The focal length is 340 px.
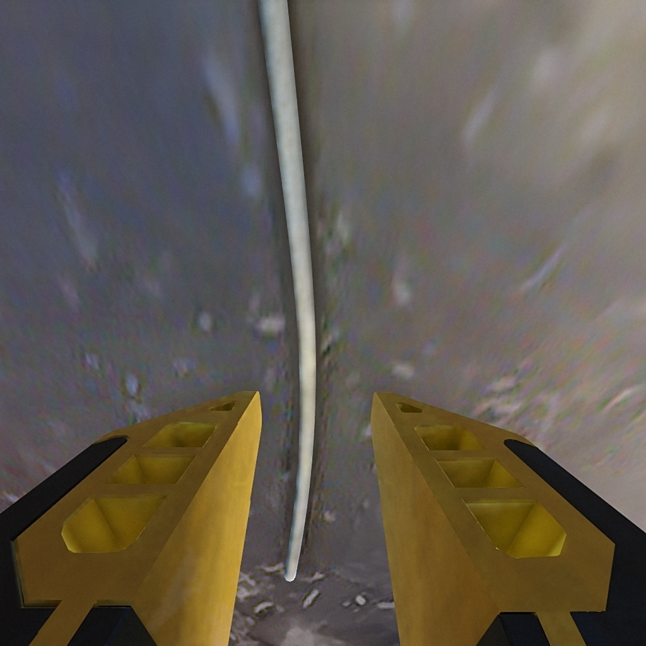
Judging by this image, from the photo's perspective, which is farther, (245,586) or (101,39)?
(245,586)

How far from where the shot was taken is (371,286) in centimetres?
9.9

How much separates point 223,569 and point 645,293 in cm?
12.8

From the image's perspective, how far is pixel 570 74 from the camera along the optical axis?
6.7 centimetres

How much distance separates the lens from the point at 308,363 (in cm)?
11.2

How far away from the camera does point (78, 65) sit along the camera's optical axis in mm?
74

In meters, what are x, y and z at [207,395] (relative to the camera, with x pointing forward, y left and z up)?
(0.124, 0.042, -0.027)

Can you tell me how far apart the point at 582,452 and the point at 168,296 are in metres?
0.164

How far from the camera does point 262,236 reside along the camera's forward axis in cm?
9.4

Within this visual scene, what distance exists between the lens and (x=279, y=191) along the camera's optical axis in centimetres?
8.8

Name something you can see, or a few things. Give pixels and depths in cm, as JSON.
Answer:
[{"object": "thin white stick", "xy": [279, 48], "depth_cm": 6.8}]

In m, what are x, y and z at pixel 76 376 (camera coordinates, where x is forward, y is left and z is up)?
(0.116, 0.085, -0.019)

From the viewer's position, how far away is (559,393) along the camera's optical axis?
11.8 centimetres

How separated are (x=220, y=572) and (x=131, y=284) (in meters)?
0.079

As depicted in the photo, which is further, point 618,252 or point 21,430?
point 21,430

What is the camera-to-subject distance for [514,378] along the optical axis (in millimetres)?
115
